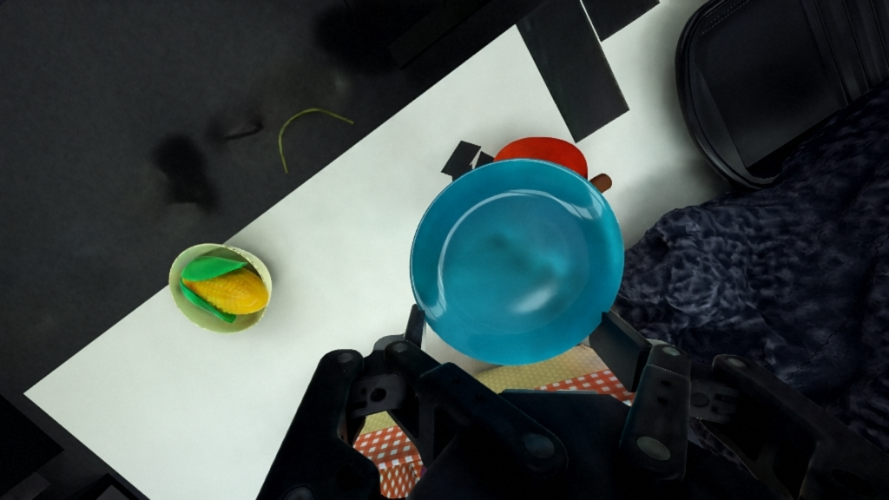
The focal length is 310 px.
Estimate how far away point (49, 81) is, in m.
0.963
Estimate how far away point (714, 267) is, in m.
0.220
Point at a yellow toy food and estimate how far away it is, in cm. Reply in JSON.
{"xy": [245, 291], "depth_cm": 24.6}
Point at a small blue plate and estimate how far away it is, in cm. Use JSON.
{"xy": [536, 239], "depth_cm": 14.6}
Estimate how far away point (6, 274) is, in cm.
112.4
